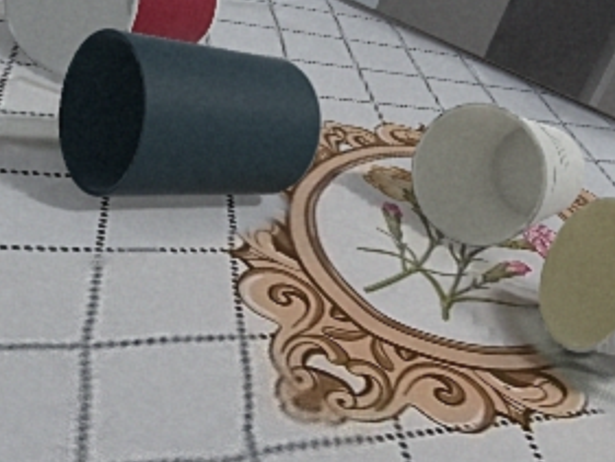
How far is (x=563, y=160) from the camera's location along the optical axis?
0.555m

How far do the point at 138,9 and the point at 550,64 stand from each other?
873 mm

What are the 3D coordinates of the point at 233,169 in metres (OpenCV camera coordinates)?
(-0.033, -0.027, 0.455)

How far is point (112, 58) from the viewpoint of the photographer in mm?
463

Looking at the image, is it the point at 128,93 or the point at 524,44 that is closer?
the point at 128,93

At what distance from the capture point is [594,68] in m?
1.284

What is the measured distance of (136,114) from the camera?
48.8 cm

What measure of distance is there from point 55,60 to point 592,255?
0.294 m

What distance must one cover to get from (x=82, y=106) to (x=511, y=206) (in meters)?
0.265

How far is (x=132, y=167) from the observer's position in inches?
16.50

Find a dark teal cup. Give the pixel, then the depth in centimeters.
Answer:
(117,110), 48.1 centimeters

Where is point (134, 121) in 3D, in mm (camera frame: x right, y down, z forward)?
(-82, -52, 488)

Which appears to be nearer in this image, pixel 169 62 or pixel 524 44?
pixel 169 62

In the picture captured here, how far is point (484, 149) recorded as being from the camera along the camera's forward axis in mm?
604

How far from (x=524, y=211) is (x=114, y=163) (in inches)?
9.87

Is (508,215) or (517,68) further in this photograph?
(517,68)

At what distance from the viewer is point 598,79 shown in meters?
1.293

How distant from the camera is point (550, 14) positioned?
1285mm
